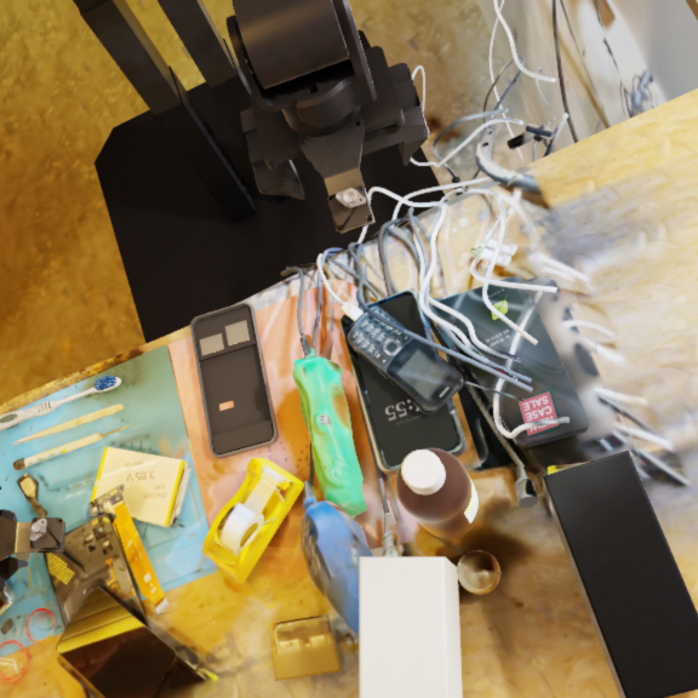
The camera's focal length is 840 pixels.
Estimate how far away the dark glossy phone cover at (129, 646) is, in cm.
72.8
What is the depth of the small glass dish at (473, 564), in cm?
68.4
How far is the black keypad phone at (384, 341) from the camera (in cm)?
81.0
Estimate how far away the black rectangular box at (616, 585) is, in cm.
63.6
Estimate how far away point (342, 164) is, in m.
0.577
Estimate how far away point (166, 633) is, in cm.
77.2
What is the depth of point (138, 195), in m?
1.681
